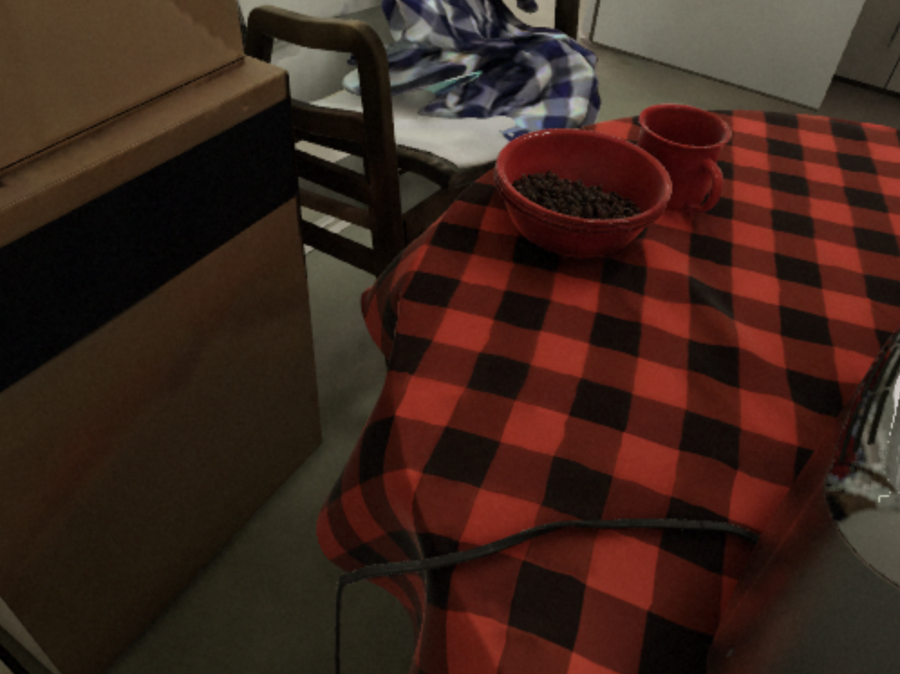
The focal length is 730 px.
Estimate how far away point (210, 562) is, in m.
1.21
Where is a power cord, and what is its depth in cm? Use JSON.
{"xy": [367, 570], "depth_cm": 42.9}
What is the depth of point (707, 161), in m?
0.71
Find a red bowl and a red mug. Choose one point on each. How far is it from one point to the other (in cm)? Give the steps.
Red bowl: pixel (617, 156), depth ≈ 73.0 cm
Red mug: pixel (689, 158), depth ≈ 71.1 cm
Difference in the image plane ≈ 6.6 cm
Depth difference = 73.0 − 71.1 = 1.9 cm
Total distance = √(difference in the image plane² + depth difference²) = √(6.6² + 1.9²) = 6.9 cm
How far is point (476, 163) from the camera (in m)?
1.10
